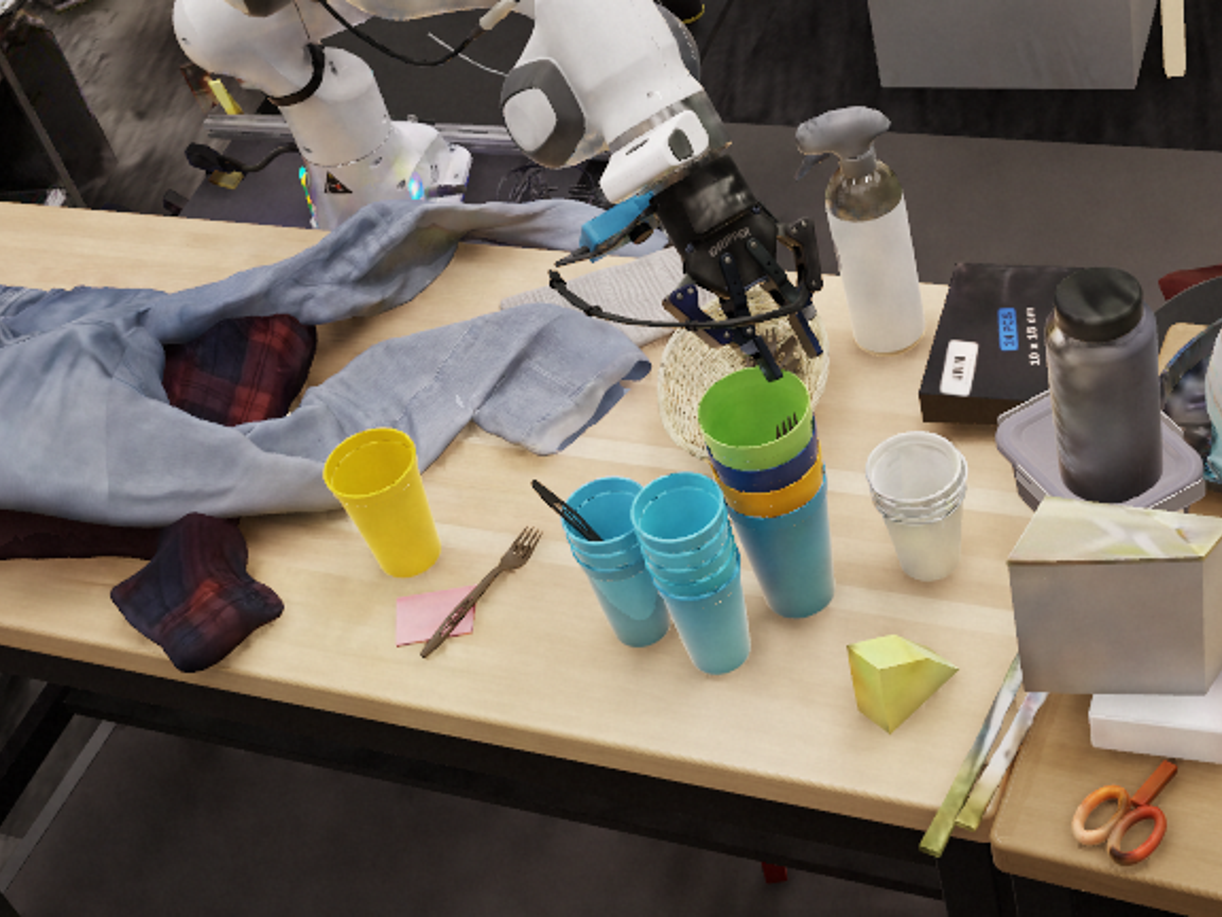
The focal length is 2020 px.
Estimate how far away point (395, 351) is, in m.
2.08
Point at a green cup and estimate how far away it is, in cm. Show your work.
Position in the image: (739, 408)
Edges: (697, 419), (812, 419)
Span in pixels = 812 − 697 = 115 px
True span ≈ 9.5 cm
Distance from the camera = focal length × true span / span in pixels = 2020 × 9.5 / 115 = 166.9 cm
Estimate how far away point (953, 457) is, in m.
1.69
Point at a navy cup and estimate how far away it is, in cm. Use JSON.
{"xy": [779, 478], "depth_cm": 160.5}
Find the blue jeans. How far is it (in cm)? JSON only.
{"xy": [113, 440], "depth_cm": 190.5}
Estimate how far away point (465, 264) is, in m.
2.20
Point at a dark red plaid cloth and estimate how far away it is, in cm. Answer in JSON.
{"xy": [172, 610], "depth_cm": 188.6}
